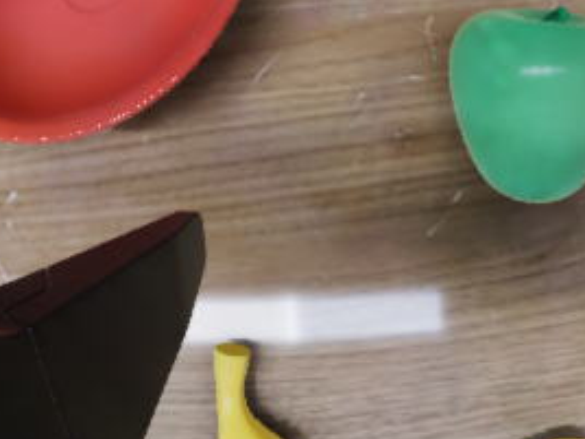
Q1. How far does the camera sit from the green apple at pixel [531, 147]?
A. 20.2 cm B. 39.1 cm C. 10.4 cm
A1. A.

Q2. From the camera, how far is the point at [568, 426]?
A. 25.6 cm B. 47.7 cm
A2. A.

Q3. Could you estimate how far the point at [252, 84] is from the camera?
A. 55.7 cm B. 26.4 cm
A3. B.

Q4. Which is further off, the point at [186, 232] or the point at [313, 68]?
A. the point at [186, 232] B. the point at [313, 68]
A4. B.

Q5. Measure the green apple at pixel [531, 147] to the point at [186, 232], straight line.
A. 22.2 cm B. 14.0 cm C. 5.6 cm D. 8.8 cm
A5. B.

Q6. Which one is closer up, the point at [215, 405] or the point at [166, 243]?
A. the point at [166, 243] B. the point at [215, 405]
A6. A.

